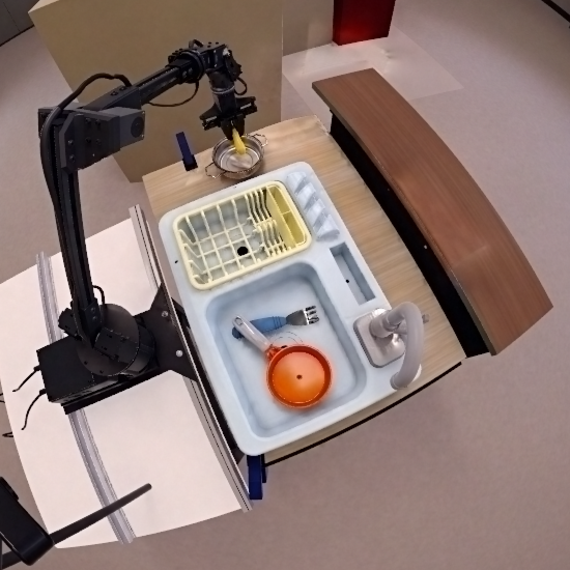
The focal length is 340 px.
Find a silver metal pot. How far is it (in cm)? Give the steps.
Pixel: (225, 159)
Edge pixels: (211, 155), (263, 155)
Apparent size = 263 - 211 = 52 px
Physical size ≈ 10.1 cm
Distance from the camera = focal length · physical size / apparent size = 340 · 10.1 / 52 = 66.0 cm
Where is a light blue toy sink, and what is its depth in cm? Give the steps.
Pixel: (343, 335)
Edge pixels: (194, 341), (368, 269)
Apparent size = √((368 - 194)² + (341 - 269)²) = 188 px
Physical size ≈ 26.5 cm
Distance from the camera = focal length · physical size / apparent size = 340 · 26.5 / 188 = 47.9 cm
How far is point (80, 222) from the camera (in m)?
0.30
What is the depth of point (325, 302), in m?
0.49
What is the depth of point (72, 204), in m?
0.28
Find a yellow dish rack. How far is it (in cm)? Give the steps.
Pixel: (284, 207)
Edge pixels: (181, 257), (298, 210)
Apparent size = √((298 - 181)² + (257 - 210)²) = 126 px
Physical size ≈ 18.9 cm
Distance from the camera = focal length · physical size / apparent size = 340 · 18.9 / 126 = 51.0 cm
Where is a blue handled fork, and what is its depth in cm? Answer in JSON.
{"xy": [300, 319], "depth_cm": 51.1}
